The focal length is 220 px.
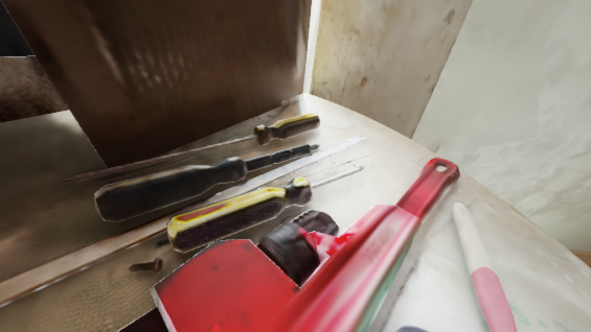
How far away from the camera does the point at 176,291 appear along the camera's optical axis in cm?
7.5

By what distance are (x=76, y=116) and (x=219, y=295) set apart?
140 mm

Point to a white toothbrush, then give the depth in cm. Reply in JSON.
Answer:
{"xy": [493, 309], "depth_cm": 9.9}

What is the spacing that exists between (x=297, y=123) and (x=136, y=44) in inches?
5.78

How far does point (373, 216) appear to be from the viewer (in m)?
0.12

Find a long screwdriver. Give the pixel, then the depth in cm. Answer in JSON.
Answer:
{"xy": [289, 124], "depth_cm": 23.2}

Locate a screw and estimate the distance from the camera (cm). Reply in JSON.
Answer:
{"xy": [154, 265], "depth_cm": 9.9}

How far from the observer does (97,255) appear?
4.10 inches

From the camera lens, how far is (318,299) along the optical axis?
80mm

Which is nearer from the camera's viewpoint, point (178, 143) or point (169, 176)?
point (169, 176)

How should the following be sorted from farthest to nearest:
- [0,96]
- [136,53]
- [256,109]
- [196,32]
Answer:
1. [256,109]
2. [196,32]
3. [136,53]
4. [0,96]

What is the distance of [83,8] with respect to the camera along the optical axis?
118 millimetres

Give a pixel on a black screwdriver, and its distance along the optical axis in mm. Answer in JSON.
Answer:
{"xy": [124, 194], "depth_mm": 115}

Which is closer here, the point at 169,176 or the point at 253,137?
the point at 169,176

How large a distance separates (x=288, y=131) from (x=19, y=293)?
0.20m

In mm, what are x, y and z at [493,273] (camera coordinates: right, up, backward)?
(101, -56, -116)

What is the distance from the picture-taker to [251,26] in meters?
0.23

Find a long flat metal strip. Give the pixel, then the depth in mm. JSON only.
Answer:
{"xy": [27, 286], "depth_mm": 88}

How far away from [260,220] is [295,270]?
4.4 centimetres

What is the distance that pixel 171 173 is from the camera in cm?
13.3

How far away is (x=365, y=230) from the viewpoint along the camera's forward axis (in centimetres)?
11.3

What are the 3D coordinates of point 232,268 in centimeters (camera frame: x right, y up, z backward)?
(-2.5, -4.1, -8.5)
